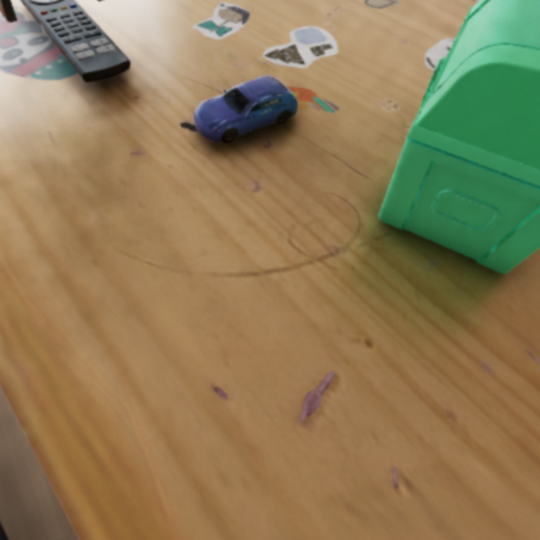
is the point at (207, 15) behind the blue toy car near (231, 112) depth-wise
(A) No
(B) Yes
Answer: (B) Yes
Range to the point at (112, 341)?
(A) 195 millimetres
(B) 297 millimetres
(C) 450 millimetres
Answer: (A) 195 millimetres
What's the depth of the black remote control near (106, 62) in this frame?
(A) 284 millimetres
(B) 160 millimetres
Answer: (A) 284 millimetres
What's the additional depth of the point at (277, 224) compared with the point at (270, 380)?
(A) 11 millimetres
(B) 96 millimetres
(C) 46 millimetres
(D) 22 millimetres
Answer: (C) 46 millimetres
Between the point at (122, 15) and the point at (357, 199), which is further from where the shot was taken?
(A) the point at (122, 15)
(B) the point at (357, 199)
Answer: (A) the point at (122, 15)
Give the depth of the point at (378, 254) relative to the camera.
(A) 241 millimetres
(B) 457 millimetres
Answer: (A) 241 millimetres
